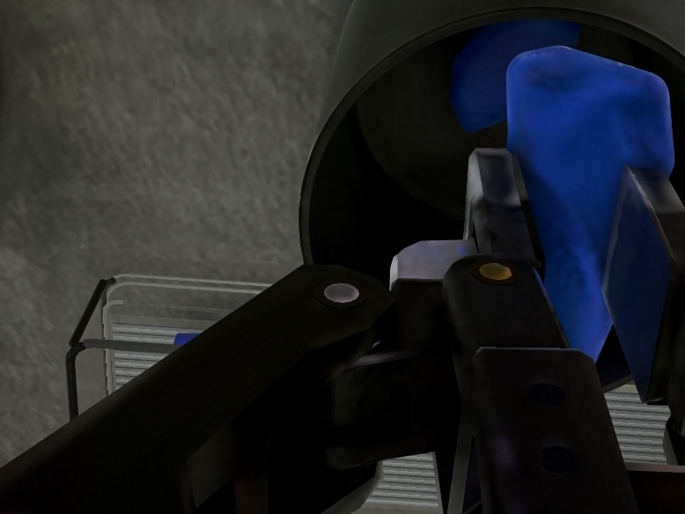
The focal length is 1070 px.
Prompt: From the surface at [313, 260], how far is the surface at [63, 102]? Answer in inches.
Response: 5.1

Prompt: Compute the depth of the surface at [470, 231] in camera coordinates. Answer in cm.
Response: 15.4

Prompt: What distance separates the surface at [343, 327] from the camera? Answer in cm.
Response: 11.5

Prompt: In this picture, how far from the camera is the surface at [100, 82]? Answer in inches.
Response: 11.7

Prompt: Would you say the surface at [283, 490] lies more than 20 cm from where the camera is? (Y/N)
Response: N.

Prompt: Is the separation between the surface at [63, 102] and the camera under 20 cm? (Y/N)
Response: N.

